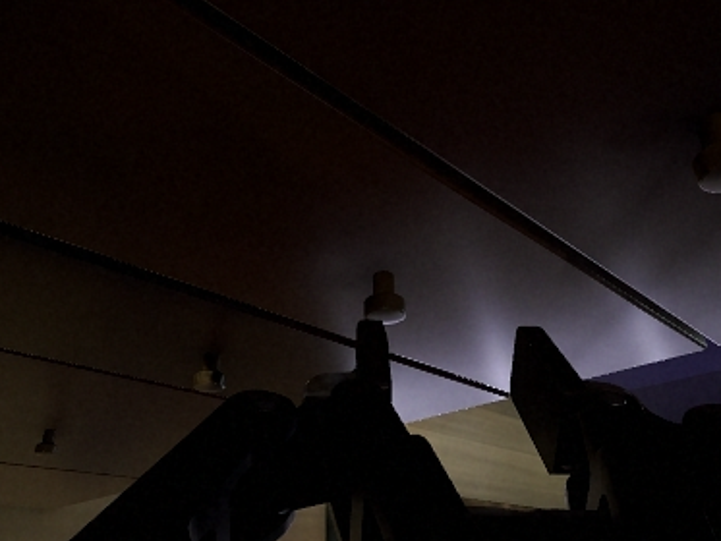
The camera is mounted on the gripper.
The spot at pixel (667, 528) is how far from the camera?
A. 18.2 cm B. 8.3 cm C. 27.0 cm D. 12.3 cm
B
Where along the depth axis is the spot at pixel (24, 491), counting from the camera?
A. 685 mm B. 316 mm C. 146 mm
A
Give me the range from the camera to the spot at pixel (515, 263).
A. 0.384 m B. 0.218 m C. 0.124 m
B
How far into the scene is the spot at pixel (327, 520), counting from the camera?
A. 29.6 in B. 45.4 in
B
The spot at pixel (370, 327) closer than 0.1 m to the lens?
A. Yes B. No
B
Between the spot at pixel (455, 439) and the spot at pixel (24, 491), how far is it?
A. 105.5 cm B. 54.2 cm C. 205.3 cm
A
